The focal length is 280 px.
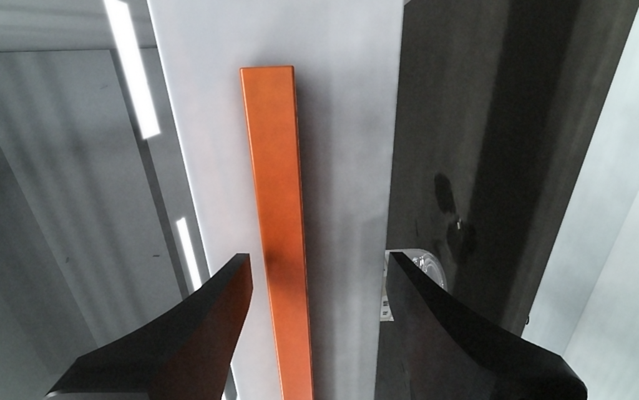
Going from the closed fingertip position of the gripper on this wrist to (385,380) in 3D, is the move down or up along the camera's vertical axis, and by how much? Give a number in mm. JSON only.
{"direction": "down", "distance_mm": 364}

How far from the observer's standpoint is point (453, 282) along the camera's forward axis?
294 millimetres

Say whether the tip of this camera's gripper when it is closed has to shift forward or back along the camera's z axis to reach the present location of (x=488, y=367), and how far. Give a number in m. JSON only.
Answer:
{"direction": "back", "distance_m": 0.072}

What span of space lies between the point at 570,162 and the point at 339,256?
141 mm

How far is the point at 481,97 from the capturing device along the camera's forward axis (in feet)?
0.768

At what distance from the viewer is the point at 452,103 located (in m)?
0.282

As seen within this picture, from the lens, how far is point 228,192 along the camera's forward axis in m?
0.142

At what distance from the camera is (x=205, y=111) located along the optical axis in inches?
4.95

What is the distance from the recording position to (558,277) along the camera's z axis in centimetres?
15.7

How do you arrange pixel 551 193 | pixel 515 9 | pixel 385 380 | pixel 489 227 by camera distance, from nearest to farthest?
pixel 551 193 < pixel 515 9 < pixel 489 227 < pixel 385 380

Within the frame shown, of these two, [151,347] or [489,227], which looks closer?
[151,347]

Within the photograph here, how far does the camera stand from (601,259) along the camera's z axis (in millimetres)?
133

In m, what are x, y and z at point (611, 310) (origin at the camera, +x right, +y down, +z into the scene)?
(0.140, 0.053, 0.134)

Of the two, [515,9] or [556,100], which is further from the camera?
[515,9]

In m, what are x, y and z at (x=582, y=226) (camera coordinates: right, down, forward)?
(0.134, 0.014, 0.141)

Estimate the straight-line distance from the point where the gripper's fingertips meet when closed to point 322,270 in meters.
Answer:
0.036

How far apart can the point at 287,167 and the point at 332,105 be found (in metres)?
0.039

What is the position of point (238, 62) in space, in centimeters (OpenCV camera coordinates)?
(-3.5, -5.8, 11.9)

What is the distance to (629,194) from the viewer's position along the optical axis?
120 millimetres

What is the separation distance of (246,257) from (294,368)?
3.29 inches

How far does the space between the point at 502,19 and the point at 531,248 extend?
0.547ft

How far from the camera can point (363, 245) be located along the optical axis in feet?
0.518

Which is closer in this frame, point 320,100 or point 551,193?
point 320,100

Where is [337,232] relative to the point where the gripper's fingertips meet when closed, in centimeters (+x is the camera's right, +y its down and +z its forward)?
(1.0, -1.5, 2.4)

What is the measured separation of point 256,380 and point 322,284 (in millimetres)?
97

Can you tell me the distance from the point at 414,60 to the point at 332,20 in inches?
12.21

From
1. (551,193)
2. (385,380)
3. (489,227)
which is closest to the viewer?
(551,193)
